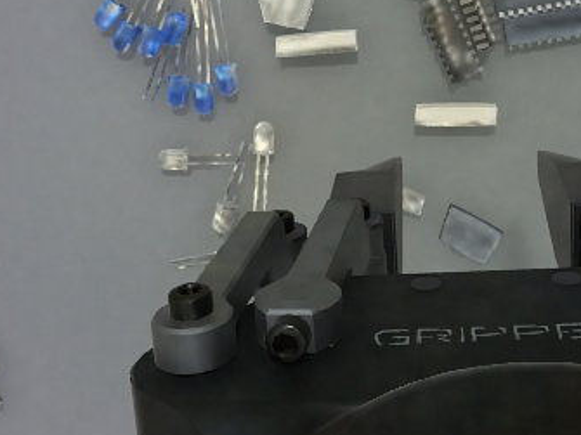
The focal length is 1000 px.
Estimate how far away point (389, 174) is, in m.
0.201
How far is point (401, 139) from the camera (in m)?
0.277
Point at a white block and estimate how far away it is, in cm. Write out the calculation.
Location: (451, 111)
Edge pixels: (414, 114), (496, 114)
Apparent size = 496 - 414 = 82 px
Physical size ≈ 2.2 cm
Distance from the camera = focal length × physical size / apparent size = 1000 × 2.2 / 82 = 26.8 cm
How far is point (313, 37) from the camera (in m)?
0.267
